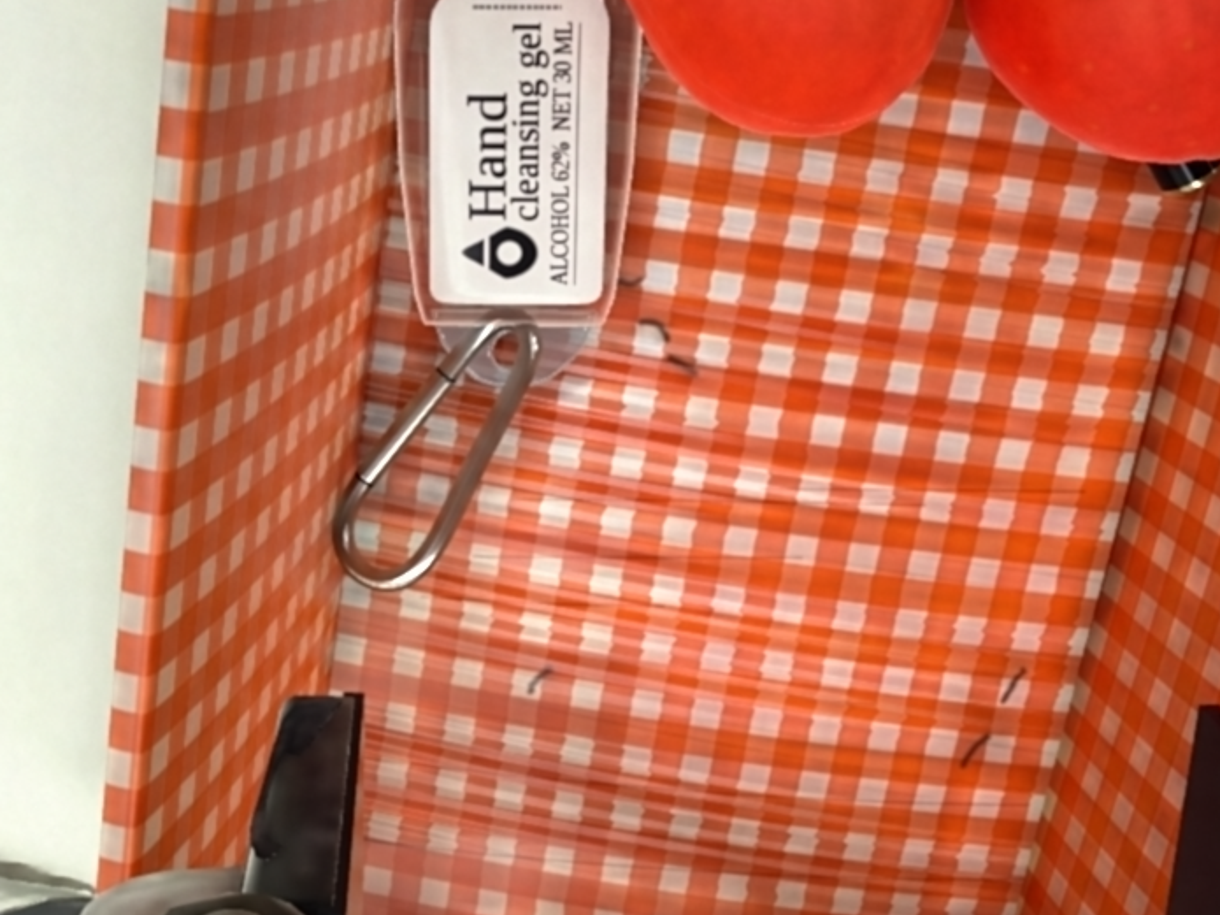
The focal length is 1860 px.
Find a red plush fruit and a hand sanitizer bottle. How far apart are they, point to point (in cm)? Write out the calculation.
Red plush fruit: pixel (1105, 11), depth ~ 23.2 cm
Hand sanitizer bottle: pixel (523, 2), depth ~ 26.8 cm
Gap across the image ~ 7.1 cm
Depth gap = 26.8 - 23.2 = 3.6 cm
Total distance = sqrt(gap across the image**2 + depth gap**2) = sqrt(7.1**2 + 3.6**2) = 8.0 cm
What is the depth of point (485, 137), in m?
0.275
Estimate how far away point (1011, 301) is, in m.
0.300
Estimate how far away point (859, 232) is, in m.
0.296
